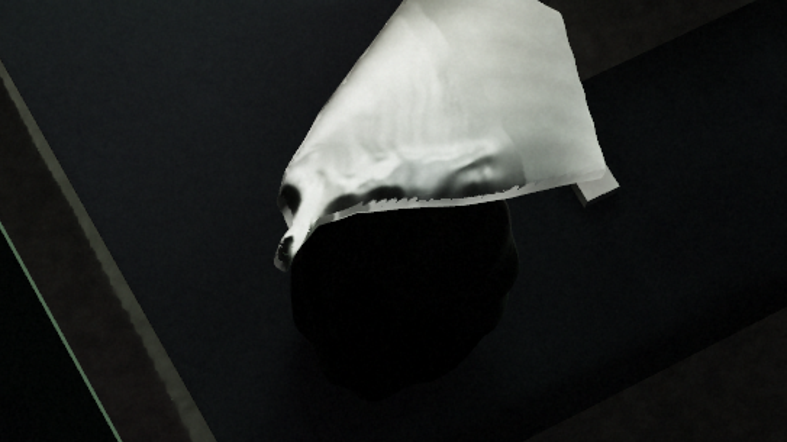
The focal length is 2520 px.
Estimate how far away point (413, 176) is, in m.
3.469
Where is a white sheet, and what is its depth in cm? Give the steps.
Pixel: (489, 77)
Edge pixels: (297, 150), (576, 67)
Span in the image = √((576 - 297)² + (150 - 67)²) = 291 px
True span ≈ 41.7 cm
Depth = focal length × true span / span in the image = 2520 × 41.7 / 291 = 361.1 cm
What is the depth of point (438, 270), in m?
3.540
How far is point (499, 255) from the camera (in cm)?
358.8
